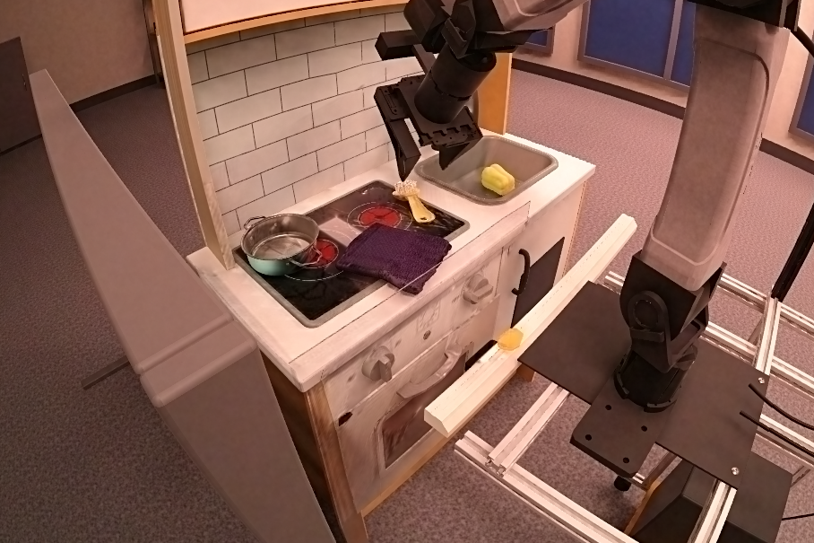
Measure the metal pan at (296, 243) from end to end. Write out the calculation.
True size ≈ 9.3 cm
Edges: (242, 249), (316, 240)
Size in pixels = √((316 - 242)² + (249 - 240)²) = 75 px
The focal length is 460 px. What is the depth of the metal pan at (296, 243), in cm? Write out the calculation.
Distance from the camera = focal length · true size / size in pixels = 460 · 9.3 / 75 = 57.0 cm
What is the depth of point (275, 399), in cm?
17.2
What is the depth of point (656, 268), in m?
0.308
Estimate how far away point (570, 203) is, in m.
0.792
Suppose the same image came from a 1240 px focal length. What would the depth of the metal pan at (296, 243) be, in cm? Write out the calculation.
Distance from the camera = focal length · true size / size in pixels = 1240 · 9.3 / 75 = 153.8 cm
